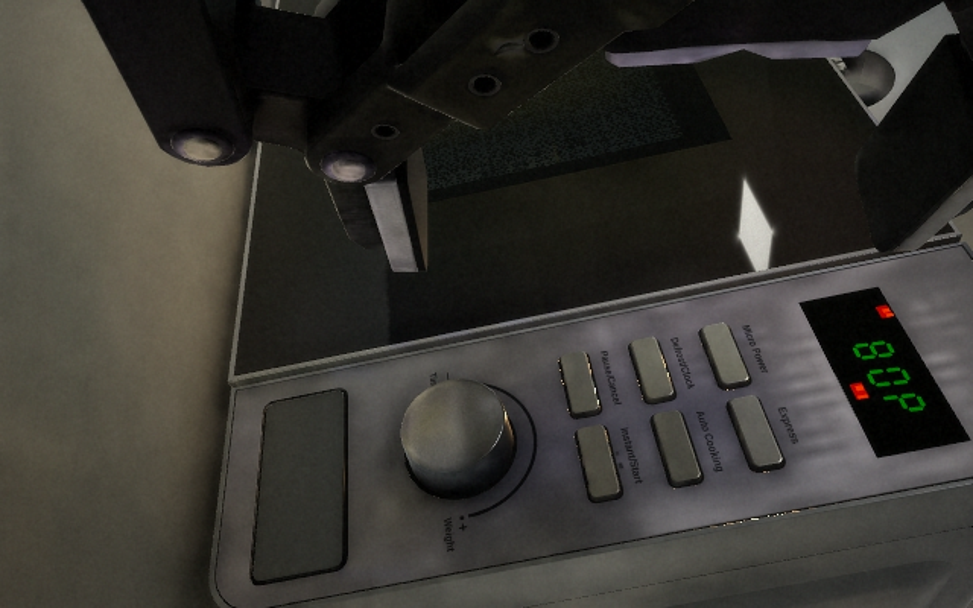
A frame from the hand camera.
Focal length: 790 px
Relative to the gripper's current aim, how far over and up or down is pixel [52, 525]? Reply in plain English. Depth aside, aligning with pixel [52, 525] needs a move of 127 mm left and 54 mm down.
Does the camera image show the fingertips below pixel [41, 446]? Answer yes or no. No.
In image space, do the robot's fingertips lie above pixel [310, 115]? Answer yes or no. No.
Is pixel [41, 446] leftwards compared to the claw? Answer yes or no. yes
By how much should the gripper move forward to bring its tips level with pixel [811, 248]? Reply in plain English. Along where the gripper points, the separation between its tips and pixel [811, 248] is 82 mm.
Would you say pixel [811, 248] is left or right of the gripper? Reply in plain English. Pixel [811, 248] lies to the gripper's right.
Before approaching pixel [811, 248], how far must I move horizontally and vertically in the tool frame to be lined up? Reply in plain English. Aligning the claw with pixel [811, 248] in the gripper frame takes 72 mm right and 37 mm up.
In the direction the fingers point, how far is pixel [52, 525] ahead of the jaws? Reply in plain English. To be level with pixel [52, 525], the gripper must still advance 27 mm.
